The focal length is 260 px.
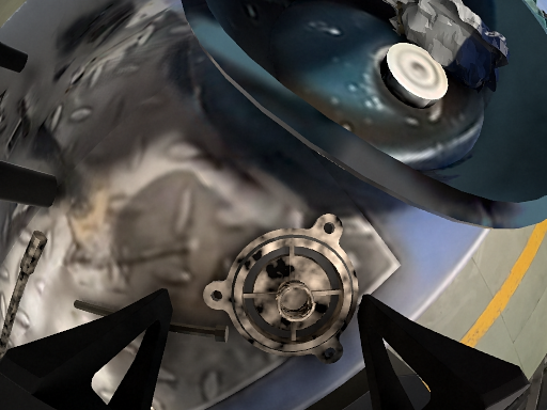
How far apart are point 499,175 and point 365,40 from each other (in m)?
0.114

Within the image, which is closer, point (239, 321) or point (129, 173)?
point (239, 321)

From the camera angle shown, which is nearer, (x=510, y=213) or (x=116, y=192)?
(x=510, y=213)

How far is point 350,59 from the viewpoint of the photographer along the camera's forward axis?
0.133 m

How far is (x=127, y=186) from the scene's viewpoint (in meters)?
0.130

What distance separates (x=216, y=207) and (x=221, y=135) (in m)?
0.039

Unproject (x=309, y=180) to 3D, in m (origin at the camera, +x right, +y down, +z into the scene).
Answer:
(0.018, -0.012, 0.131)

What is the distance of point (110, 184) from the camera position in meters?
0.131

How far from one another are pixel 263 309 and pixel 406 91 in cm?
13.4

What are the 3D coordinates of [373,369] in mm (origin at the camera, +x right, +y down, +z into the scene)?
(40, 66, 83)

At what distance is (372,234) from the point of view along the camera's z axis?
0.127m

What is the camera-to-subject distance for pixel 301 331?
11.3cm

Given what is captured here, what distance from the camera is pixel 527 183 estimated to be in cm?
7.5

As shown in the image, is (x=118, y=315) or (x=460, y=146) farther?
(x=460, y=146)

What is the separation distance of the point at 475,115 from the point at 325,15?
0.121 m

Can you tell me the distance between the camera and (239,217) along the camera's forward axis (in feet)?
0.420

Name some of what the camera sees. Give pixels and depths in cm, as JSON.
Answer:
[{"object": "round metal cover", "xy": [276, 311], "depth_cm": 11.4}, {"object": "long thin bolt", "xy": [216, 332], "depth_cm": 11.1}]

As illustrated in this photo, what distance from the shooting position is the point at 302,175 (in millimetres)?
131
